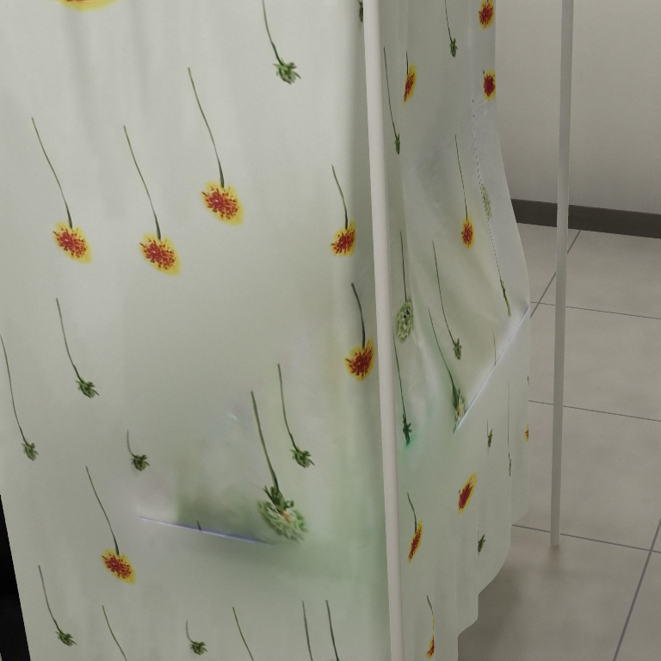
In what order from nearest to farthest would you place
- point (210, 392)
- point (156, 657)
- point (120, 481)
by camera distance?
1. point (210, 392)
2. point (120, 481)
3. point (156, 657)

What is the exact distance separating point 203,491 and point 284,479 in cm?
16.6

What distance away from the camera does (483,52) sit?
9.832 feet

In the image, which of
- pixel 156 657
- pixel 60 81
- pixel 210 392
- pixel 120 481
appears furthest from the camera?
pixel 156 657

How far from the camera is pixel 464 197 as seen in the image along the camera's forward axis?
285.3 centimetres

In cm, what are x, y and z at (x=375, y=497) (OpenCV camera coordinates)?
(7.6, 28.2, 249.2)

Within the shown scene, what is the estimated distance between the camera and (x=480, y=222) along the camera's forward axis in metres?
2.959

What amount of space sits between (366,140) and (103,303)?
21.36 inches

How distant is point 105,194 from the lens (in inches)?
93.32

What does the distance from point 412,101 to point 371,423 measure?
22.77 inches

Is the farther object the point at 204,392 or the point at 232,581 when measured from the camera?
the point at 232,581

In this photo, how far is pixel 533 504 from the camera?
3.861m

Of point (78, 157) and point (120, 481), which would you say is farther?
point (120, 481)

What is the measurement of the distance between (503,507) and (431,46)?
114.9 centimetres

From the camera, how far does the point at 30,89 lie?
232.1 cm

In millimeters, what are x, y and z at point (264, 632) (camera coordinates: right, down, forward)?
(-120, 550, 2697)

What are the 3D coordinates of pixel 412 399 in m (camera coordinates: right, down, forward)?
(0.146, 0.123, 2.627)

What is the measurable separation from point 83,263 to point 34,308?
14.8 cm

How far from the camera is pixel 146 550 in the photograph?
271.3cm

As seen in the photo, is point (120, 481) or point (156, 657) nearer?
point (120, 481)

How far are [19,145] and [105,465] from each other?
609 millimetres

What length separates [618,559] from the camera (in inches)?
143.42

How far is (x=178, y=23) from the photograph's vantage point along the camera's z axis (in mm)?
2188
